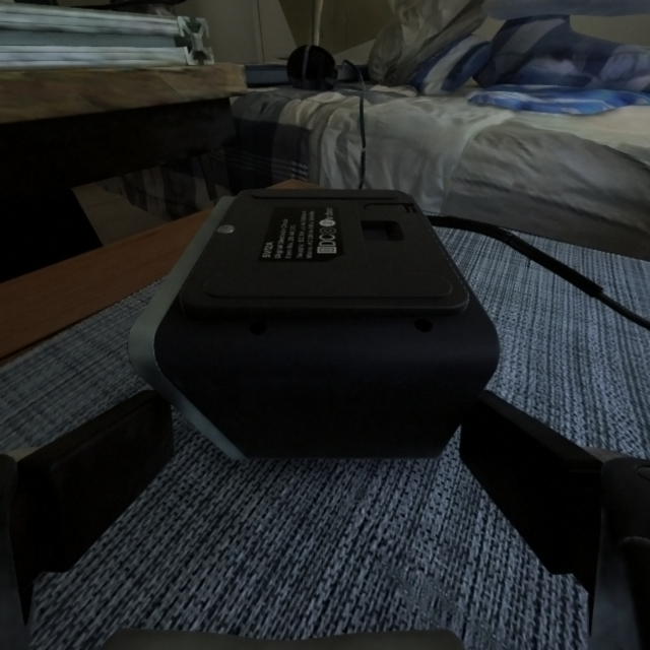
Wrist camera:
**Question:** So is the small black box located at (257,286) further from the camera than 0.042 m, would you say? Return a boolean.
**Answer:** true

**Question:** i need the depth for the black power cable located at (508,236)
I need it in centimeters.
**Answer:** approximately 10.5 cm

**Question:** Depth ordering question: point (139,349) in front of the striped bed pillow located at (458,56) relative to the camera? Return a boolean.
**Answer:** true

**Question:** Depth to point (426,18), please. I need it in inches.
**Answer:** approximately 29.0 in

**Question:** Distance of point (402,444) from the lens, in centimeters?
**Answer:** approximately 9.0 cm

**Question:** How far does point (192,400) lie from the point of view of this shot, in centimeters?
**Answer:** approximately 7.3 cm

